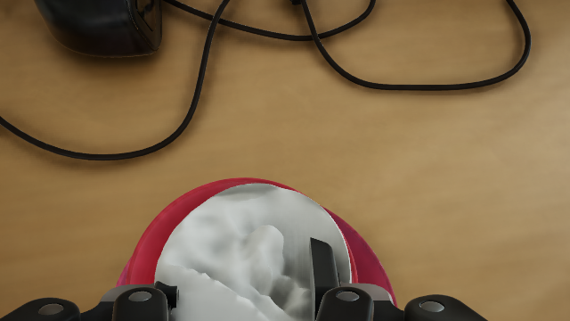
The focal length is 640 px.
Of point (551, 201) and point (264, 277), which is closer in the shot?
point (264, 277)

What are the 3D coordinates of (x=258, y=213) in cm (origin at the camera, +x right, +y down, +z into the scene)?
(-0.8, 1.6, 19.0)

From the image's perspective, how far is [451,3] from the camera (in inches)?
15.37

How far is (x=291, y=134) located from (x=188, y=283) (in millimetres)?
202

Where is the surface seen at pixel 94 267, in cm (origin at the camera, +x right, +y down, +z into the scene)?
(-9.4, 5.3, 31.9)

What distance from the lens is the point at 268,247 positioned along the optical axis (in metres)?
0.174

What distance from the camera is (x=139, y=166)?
1.123ft

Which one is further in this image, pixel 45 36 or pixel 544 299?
pixel 45 36

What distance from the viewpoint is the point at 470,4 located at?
391 mm

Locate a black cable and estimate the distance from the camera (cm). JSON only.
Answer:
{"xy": [223, 21], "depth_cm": 37.1}

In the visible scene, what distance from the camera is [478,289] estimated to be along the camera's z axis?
0.319 m

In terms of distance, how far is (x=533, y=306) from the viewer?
316mm

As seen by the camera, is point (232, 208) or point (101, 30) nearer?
point (232, 208)

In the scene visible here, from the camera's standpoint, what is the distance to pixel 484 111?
0.360m

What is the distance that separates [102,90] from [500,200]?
0.225 meters

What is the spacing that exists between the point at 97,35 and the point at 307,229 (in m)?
0.206

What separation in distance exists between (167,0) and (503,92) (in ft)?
0.660

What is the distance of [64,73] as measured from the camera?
36.5 centimetres
